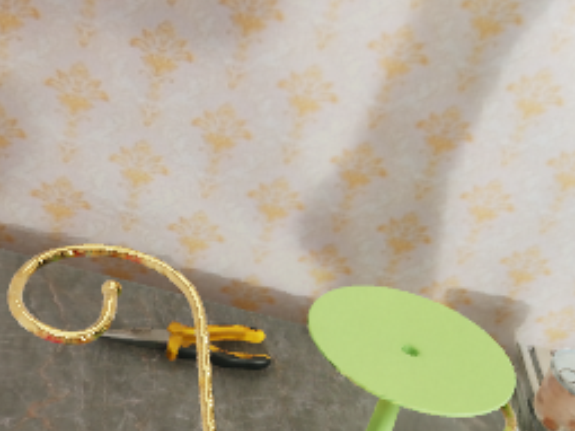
> Relative to the green wine glass at [429, 373], how far back does the short cylinder at [567, 386] sit? Use a full sentence.
The short cylinder at [567, 386] sits deeper in the scene than the green wine glass at [429, 373], by 506 millimeters.
> Looking at this photo, what's the depth of point [5, 86]? Use a full sentence.
Point [5, 86] has a depth from the camera of 829 millimeters.
> Let me know the depth of point [282, 262]. Use a full sentence.
Measured from the camera, point [282, 262] is 908 millimeters away.
> Please verify whether the lens is less than 400 millimeters from point [535, 265].
no
